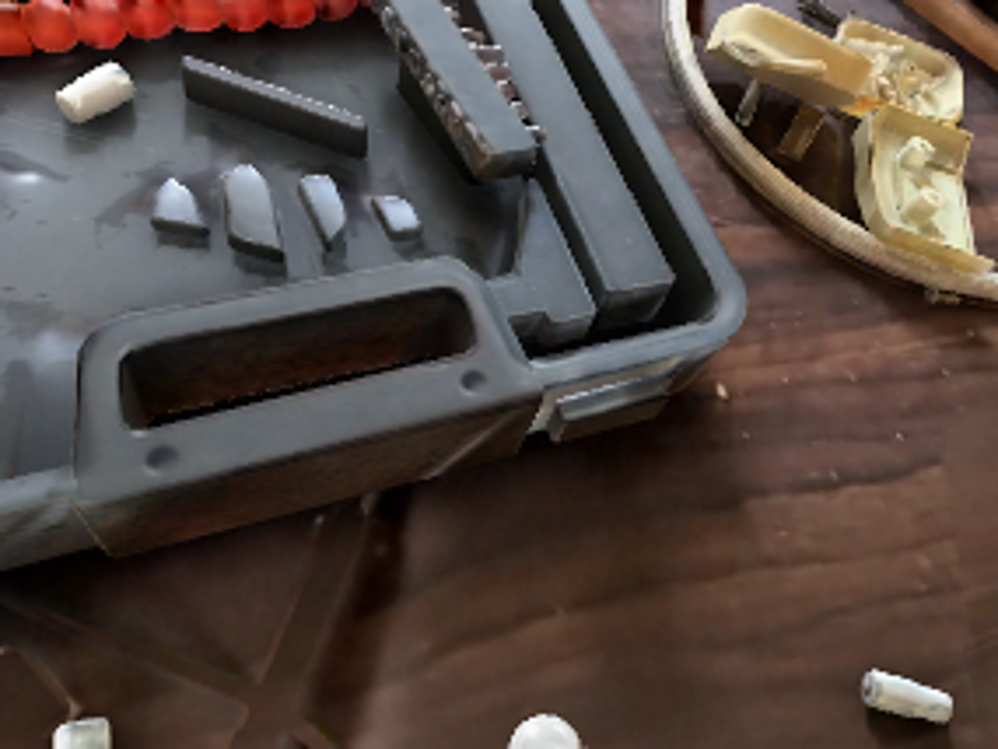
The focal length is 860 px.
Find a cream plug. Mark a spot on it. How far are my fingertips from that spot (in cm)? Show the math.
Where the fingertips would meet: pixel (545, 744), depth ~ 12.4 cm
Cream plug: pixel (810, 54), depth ~ 26.0 cm
Ahead = object depth - fingertip depth = 26.0 - 12.4 = 13.6 cm
Right of the fingertips ~ 7.9 cm
Down from the fingertips ~ -15.2 cm
Straight-line distance = sqrt(ahead**2 + right**2 + down**2) = sqrt(13.6**2 + 7.9**2 + (-15.2)**2) = 21.9 cm
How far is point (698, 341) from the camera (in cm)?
20.3
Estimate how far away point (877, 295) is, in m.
0.27
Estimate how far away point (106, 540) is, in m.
0.17
